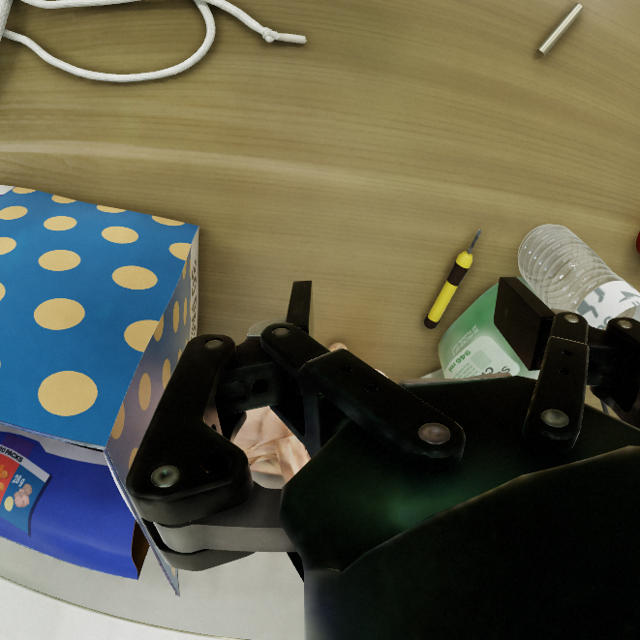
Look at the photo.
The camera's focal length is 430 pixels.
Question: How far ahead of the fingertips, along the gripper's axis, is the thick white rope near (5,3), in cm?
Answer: 12.9

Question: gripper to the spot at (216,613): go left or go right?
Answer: left

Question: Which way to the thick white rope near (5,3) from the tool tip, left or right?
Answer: left

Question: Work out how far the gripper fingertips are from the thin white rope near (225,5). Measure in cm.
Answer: 23.2

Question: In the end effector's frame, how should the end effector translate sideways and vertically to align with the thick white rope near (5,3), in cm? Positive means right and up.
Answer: -28.6, 19.1

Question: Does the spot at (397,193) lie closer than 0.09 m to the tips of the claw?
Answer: No

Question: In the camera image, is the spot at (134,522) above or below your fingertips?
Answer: Below

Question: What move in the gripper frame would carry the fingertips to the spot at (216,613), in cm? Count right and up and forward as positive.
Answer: -14.9, -33.8, 0.8

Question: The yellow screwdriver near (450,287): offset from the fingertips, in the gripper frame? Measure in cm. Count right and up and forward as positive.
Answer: 7.6, -7.5, 17.2

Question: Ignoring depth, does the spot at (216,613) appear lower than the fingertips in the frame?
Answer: Yes

